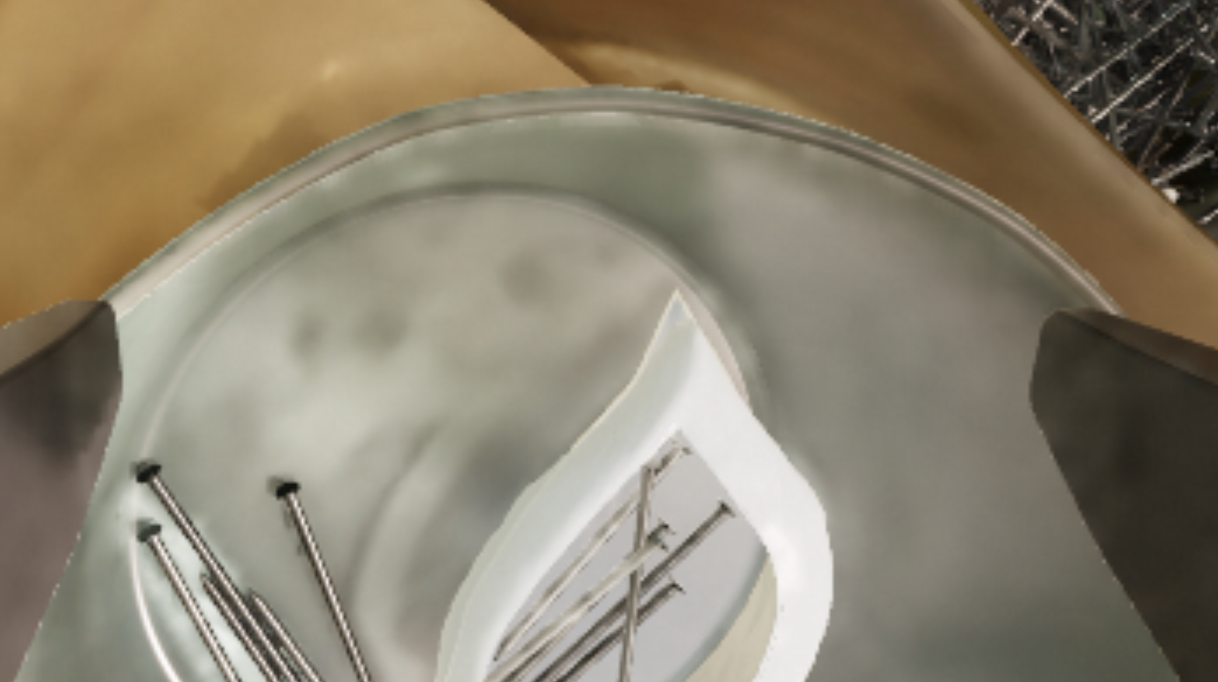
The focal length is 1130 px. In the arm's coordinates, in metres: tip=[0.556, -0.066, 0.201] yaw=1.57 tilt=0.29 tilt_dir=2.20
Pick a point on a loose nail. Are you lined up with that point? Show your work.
Loose nail: at (341, 620)
Going straight down, the gripper lands at: (375, 158)
Offset right in the picture ≈ -0.003 m
Offset up in the picture ≈ -0.122 m
Picture right, in the arm's axes = (cos(yaw), sin(yaw)) = (cos(1.57), sin(1.57)) = (0.001, 1.000)
Picture up, in the arm's axes = (-sin(yaw), cos(yaw)) = (-1.000, 0.001)
Move = offset right × picture right + offset up × picture up = -0.003 × (0.001, 1.000) + (-0.122) × (-1.000, 0.001) = (0.122, -0.003) m
Target = tip + move = (0.556, -0.066) + (0.122, -0.003) = (0.678, -0.069) m
Distance to move = √(0.122² + (-0.003)²) = 0.122 m
Lined up (within 0.02 m)? 0.122 ≥ 0.02, so no
